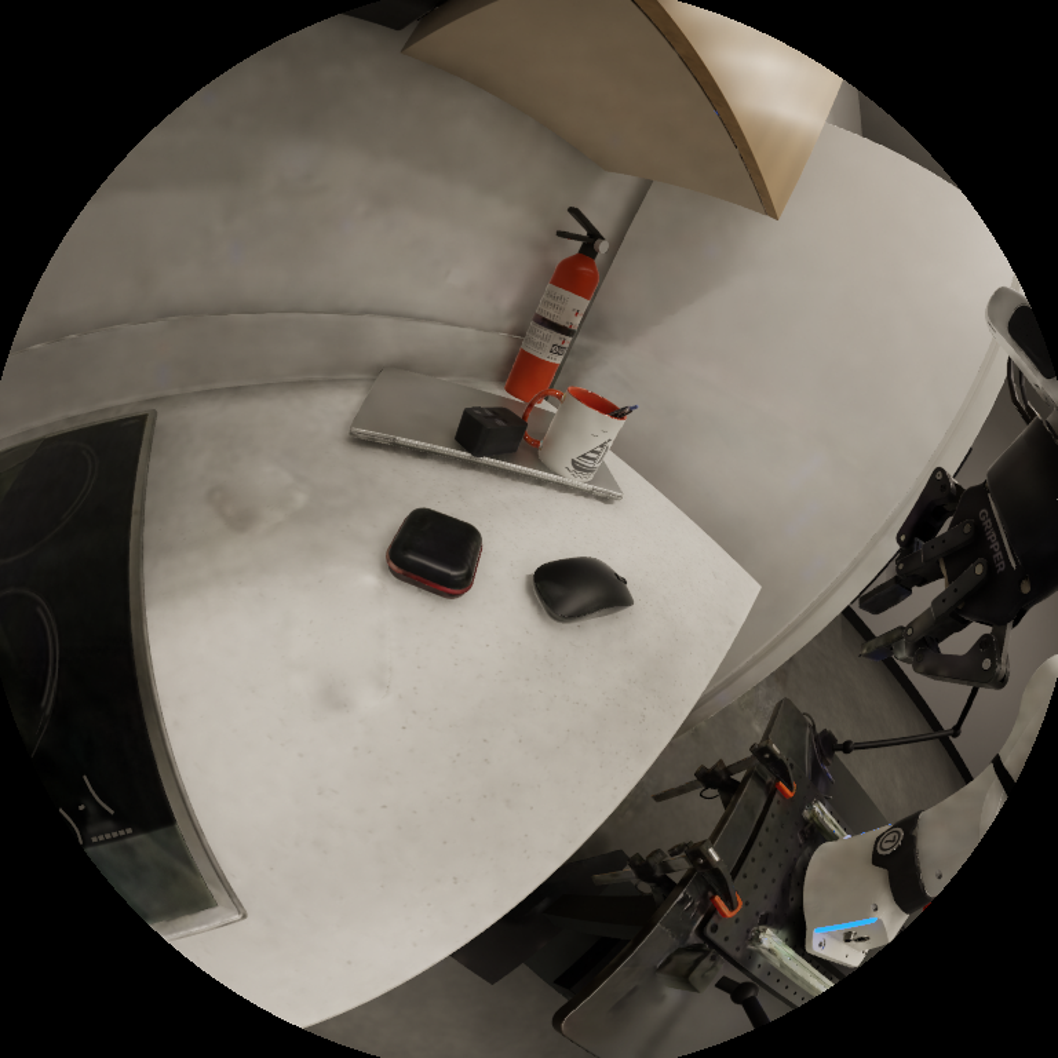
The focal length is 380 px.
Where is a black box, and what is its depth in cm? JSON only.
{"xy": [498, 420], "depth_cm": 42.4}
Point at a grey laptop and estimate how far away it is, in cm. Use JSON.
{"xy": [434, 411], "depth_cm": 47.5}
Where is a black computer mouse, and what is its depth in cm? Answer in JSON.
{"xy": [582, 579], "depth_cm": 32.0}
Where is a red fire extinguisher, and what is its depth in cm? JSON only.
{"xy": [573, 274], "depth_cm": 54.4}
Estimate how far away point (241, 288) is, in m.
0.312
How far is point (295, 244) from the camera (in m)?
0.320
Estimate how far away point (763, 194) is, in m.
0.289
